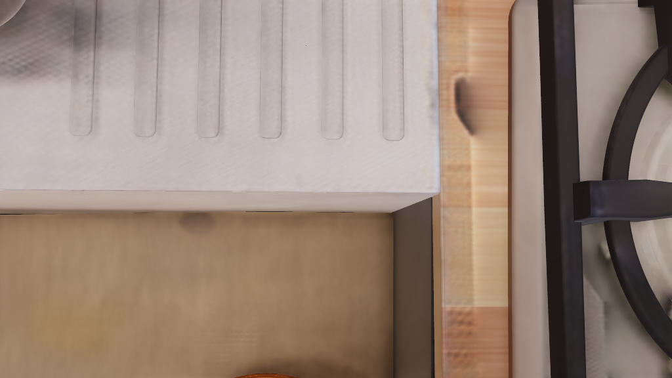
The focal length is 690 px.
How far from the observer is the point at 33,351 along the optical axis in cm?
28.4

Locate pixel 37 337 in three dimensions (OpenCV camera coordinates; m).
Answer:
(-0.123, 0.061, 0.285)

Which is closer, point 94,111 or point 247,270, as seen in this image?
point 94,111

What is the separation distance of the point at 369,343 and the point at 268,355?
0.042 meters

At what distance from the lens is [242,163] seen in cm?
20.3

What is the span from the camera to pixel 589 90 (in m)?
0.201

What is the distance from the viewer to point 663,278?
195 millimetres

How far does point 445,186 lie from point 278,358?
0.403 ft

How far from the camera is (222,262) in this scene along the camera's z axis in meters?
0.292

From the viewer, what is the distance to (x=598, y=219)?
0.599 ft

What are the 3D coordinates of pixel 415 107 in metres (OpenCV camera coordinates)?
(0.024, -0.024, 0.209)

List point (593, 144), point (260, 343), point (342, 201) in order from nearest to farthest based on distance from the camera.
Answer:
point (593, 144), point (342, 201), point (260, 343)

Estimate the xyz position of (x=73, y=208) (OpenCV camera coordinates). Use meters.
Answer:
(-0.106, 0.008, 0.278)

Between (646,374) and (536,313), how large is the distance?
0.116 feet

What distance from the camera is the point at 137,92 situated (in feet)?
0.663

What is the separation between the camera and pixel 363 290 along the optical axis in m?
0.293

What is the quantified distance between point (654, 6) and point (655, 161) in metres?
0.044

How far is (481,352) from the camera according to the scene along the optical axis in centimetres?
20.3

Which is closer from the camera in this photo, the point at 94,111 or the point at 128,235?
the point at 94,111

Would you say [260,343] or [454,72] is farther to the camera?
[260,343]

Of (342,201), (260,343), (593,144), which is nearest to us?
(593,144)

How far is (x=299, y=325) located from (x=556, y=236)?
0.135 meters
